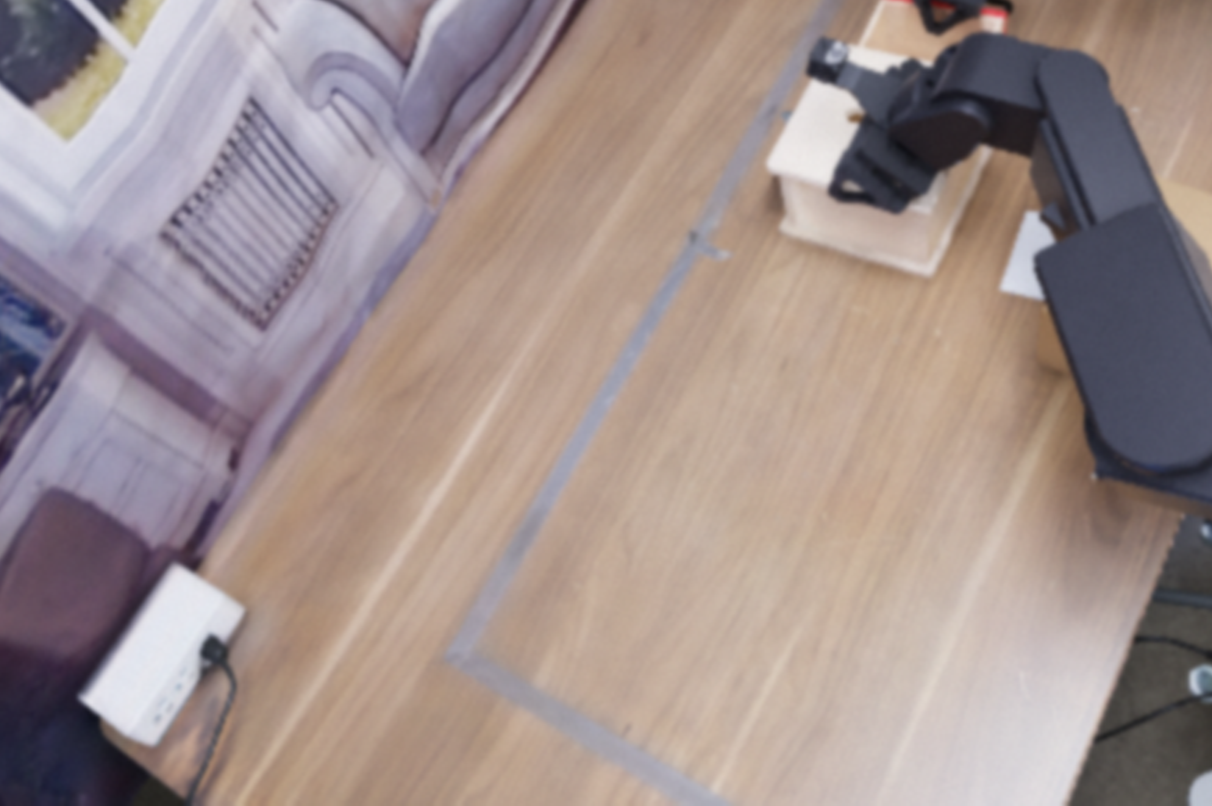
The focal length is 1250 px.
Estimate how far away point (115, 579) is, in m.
1.100
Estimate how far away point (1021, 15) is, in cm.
124.6
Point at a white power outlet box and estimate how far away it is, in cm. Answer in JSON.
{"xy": [148, 693], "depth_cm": 108.1}
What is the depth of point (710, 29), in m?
1.355
